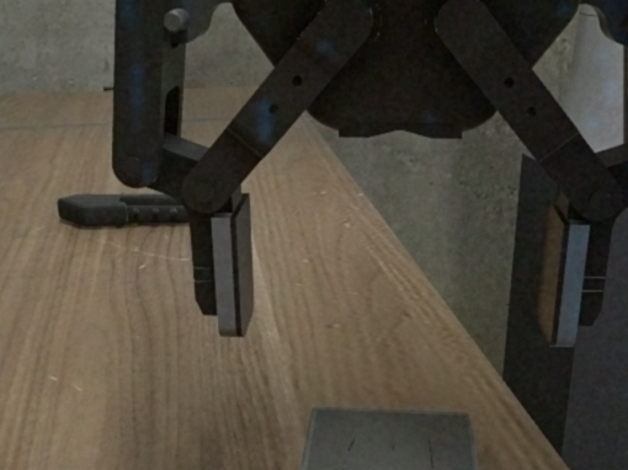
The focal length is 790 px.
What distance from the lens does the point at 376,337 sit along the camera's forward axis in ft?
1.413

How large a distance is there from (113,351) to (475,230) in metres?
0.985

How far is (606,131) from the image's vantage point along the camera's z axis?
694 mm

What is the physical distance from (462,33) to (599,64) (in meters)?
0.564

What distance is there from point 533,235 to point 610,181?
619 mm

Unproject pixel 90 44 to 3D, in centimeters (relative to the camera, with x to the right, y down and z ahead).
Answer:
(-31.4, -26.7, 112.4)

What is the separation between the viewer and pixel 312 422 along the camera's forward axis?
257 millimetres

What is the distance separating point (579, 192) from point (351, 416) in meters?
0.110

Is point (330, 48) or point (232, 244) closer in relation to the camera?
point (330, 48)

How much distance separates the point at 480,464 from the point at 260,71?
3.038ft

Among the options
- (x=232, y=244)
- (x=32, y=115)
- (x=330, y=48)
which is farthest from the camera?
(x=32, y=115)

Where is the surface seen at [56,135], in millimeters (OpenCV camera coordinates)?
(-285, -109, 883)

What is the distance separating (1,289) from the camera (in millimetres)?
496

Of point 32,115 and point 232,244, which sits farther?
point 32,115

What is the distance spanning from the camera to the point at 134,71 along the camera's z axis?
197mm

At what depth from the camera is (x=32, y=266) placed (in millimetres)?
531

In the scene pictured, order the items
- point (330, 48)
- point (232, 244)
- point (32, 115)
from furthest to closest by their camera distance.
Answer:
point (32, 115), point (232, 244), point (330, 48)

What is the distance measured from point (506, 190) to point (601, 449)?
602mm

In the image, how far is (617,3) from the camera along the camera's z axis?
188mm

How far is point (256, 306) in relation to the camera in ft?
1.538

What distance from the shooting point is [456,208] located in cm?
130.6

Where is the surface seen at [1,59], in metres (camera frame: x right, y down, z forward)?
(-0.433, -0.243, 1.112)
